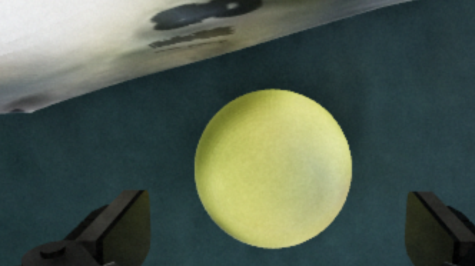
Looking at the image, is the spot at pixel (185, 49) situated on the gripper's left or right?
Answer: left
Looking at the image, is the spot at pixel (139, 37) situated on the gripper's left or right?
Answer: left
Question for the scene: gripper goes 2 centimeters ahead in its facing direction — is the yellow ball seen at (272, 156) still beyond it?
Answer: no
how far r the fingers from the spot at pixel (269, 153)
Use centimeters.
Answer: 2.0 centimeters
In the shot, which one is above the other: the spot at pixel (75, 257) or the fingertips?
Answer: the fingertips
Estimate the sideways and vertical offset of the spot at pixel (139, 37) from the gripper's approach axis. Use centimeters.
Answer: left 4.7 centimeters; up 5.9 centimeters
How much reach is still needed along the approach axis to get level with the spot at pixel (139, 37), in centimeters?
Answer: 0.9 centimeters
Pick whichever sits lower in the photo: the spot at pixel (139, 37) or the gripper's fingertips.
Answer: the gripper's fingertips
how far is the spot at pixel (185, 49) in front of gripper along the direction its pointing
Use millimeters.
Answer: 42 millimeters
